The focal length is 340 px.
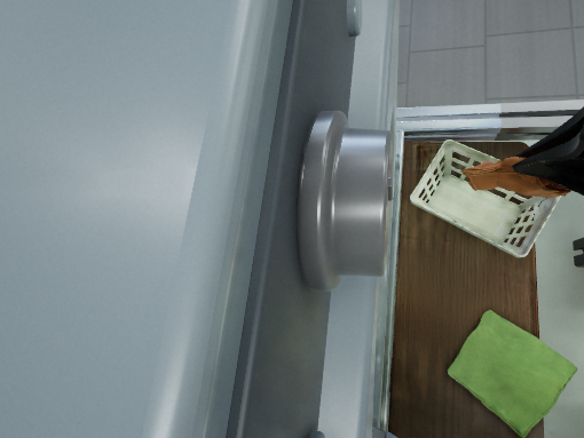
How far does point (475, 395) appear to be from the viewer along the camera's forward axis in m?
0.42

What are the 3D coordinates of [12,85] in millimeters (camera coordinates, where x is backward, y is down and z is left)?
(-60, -25, 52)

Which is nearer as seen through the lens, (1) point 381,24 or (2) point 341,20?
(2) point 341,20

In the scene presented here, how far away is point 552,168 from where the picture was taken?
0.29m

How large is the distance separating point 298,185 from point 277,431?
2.02 inches

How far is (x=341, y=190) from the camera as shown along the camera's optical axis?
74mm

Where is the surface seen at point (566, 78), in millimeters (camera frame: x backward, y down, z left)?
(-1308, -547, -1060)

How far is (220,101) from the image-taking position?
4.6 cm

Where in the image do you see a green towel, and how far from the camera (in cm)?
(511, 382), 41.5 cm

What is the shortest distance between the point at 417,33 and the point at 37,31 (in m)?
1.79

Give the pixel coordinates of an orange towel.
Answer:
[511, 181]

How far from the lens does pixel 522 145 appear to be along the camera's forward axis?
482 millimetres

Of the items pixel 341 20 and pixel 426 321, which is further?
pixel 426 321

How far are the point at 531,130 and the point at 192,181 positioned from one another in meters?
0.55

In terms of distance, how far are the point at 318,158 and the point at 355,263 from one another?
0.03 meters

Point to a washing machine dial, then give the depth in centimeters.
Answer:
(347, 215), 7.4 centimeters

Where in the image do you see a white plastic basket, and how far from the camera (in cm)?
[468,212], 48.0 cm

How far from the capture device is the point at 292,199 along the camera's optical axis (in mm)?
71

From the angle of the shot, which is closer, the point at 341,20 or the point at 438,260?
the point at 341,20

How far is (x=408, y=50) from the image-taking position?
151.9 centimetres

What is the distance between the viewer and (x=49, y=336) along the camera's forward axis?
4.4 centimetres
